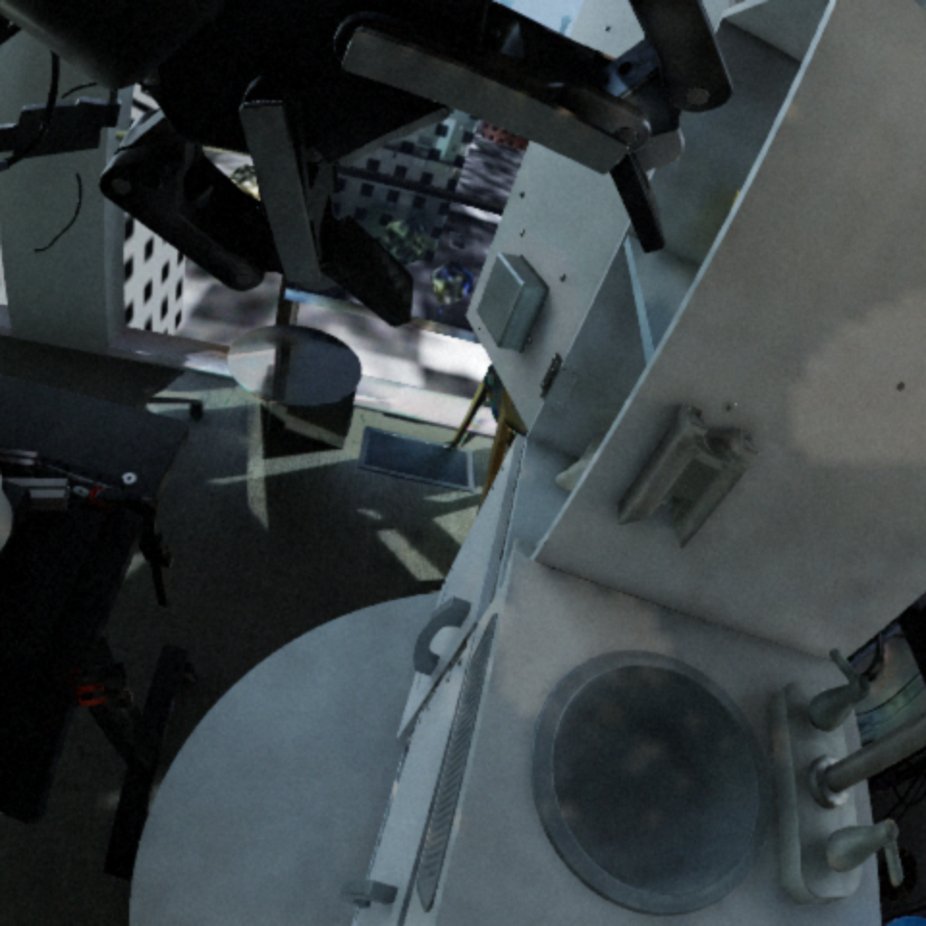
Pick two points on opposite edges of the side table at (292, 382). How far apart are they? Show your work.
Real size ≈ 38.9 cm
Endpoints: (233, 378), (356, 387)
Apparent size = √((356 - 233)² + (387 - 378)²) = 123 px
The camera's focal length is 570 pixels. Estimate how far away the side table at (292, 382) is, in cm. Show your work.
Distance from the camera = focal length × real size / apparent size = 570 × 38.9 / 123 = 180.3 cm
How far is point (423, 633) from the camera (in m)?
0.504
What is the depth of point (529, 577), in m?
0.356
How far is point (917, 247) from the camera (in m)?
0.193
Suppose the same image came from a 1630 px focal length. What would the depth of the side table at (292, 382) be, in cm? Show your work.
Distance from the camera = focal length × real size / apparent size = 1630 × 38.9 / 123 = 515.5 cm
